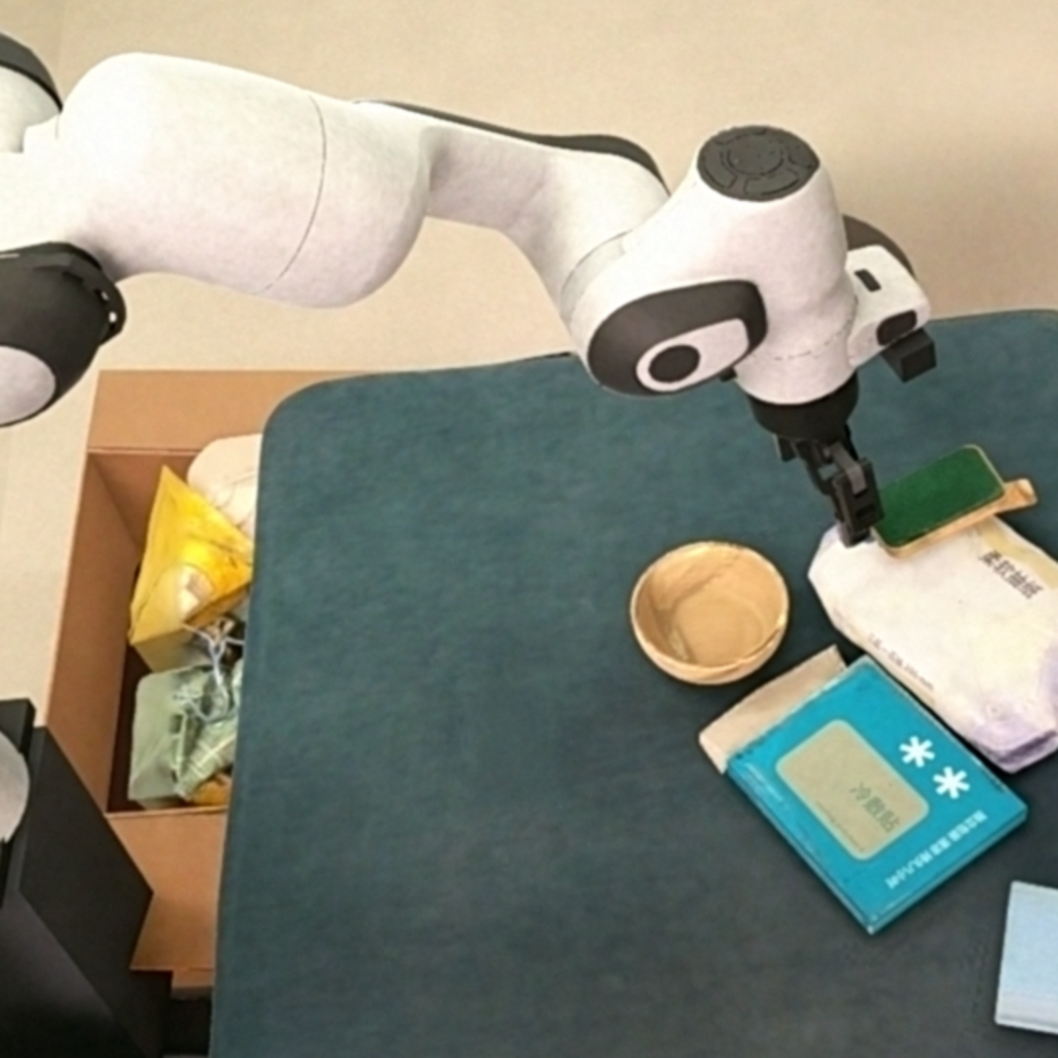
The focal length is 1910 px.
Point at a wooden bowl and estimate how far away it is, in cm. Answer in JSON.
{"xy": [720, 610], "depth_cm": 145.9}
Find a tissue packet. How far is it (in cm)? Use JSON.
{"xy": [942, 618], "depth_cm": 138.7}
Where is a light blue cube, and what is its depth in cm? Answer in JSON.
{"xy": [1039, 979], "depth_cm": 120.2}
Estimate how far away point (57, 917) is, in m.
1.452
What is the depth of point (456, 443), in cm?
159.6
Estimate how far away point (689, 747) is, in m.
1.395
